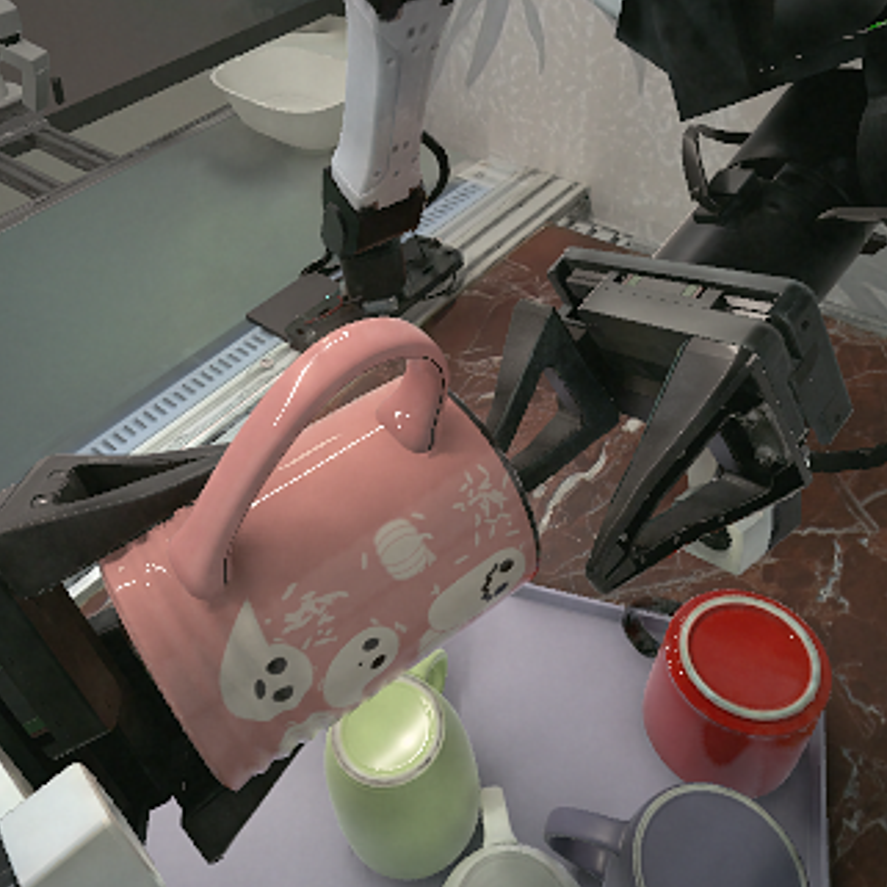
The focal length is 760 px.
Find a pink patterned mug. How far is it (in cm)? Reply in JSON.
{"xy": [263, 601], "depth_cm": 20.7}
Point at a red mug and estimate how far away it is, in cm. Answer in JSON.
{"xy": [733, 700], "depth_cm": 38.5}
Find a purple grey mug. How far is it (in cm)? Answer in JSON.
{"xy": [703, 885], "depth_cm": 33.0}
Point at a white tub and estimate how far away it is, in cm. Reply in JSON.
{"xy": [288, 87], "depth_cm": 116.3}
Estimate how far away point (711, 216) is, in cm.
26.0
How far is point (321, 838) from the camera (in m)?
0.43
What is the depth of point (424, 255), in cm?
78.6
